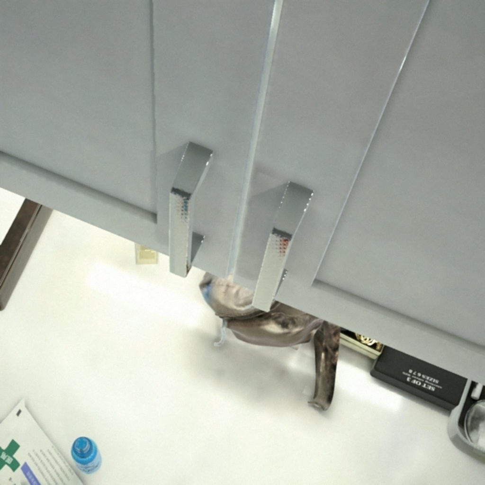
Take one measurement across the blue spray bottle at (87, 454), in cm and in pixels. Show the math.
Physical size ≈ 3.1 cm
Edge pixels: (73, 461), (98, 449)
Size in pixels = √((98 - 73)² + (461 - 449)²) = 28 px
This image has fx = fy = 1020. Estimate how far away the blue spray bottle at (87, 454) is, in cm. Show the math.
Distance = focal length · physical size / size in pixels = 1020 · 3.1 / 28 = 112.9 cm
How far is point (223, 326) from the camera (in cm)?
120.9
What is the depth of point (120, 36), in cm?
52.1
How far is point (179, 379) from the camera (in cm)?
126.8
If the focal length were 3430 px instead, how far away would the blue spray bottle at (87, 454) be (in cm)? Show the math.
Distance = focal length · physical size / size in pixels = 3430 · 3.1 / 28 = 379.8 cm
